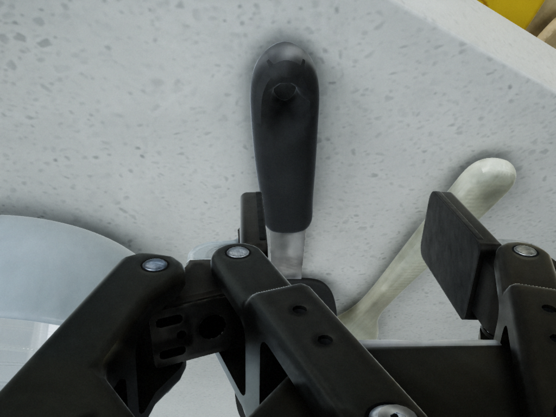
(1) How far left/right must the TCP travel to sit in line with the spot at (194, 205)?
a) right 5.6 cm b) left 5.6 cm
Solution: b) left 5.6 cm
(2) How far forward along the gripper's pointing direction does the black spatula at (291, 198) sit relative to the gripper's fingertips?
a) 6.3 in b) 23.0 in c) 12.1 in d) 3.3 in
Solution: d) 3.3 in
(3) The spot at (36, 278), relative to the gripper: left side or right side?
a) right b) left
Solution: b) left
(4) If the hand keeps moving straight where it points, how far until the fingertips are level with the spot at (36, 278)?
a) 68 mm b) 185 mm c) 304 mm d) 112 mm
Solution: a) 68 mm
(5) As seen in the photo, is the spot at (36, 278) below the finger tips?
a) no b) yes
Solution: b) yes
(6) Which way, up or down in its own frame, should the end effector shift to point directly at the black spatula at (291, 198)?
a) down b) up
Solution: a) down
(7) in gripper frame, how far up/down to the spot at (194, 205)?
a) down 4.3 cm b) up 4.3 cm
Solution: a) down 4.3 cm
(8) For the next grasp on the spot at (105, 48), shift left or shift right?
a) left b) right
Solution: a) left
